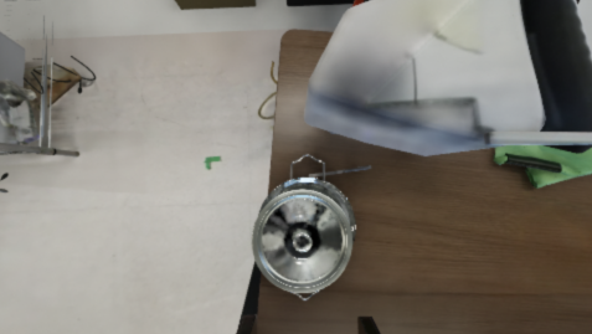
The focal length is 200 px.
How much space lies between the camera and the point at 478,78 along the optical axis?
110 mm

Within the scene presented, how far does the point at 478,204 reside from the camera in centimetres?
23.3

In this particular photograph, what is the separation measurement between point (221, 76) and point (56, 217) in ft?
3.28

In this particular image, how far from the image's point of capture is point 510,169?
0.770 ft

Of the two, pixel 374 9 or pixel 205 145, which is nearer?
pixel 374 9

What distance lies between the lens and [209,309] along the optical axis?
0.92m

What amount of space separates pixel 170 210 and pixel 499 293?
108.2 centimetres

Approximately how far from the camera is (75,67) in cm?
100.1

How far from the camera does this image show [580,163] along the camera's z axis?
0.686ft

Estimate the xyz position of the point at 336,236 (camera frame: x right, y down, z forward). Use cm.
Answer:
(4.1, 6.9, 20.1)

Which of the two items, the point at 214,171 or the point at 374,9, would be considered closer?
the point at 374,9

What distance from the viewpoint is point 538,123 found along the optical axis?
10.8 cm

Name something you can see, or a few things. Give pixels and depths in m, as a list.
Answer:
- round silver cookware [318, 250]: 0.197 m
- white angular block [484, 60]: 0.111 m
- silver pot [348, 207]: 0.206 m

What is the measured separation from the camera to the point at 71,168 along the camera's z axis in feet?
3.18

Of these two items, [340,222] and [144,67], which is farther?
[144,67]

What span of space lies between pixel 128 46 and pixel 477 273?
1462mm

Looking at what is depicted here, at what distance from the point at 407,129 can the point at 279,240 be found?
0.15m

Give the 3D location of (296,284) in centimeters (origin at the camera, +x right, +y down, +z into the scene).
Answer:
(0.0, 11.3, 19.6)
